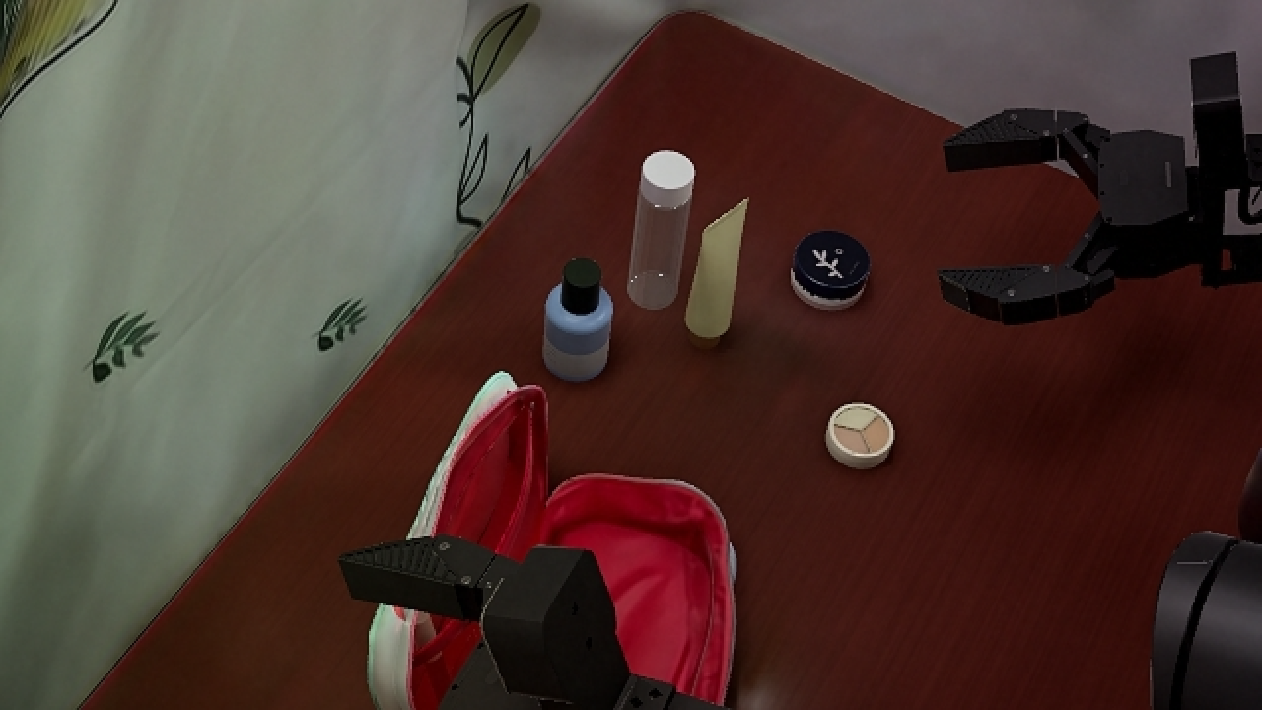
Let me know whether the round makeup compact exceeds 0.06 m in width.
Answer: No.
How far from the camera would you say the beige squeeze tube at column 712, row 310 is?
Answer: Maybe 1.24 m.
